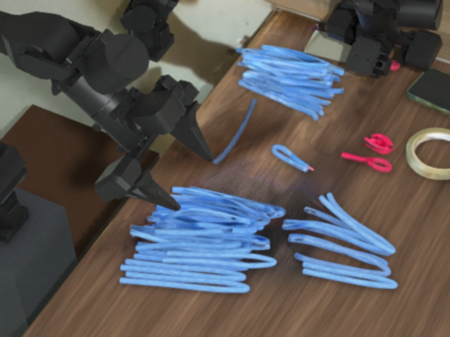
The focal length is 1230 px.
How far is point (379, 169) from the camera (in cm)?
191.1
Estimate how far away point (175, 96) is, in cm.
147.6
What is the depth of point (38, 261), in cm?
188.2
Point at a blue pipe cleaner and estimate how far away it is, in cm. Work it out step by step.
Position in the image: (301, 98)
Edges: (244, 77), (323, 108)
Span in the image = sqrt((323 - 244)^2 + (108 - 77)^2) = 85 px
Actual span: about 14.8 cm
Depth = focal length * actual span / span in the image = 1230 * 14.8 / 85 = 214.2 cm
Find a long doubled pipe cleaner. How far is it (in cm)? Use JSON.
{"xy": [243, 221], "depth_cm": 181.3}
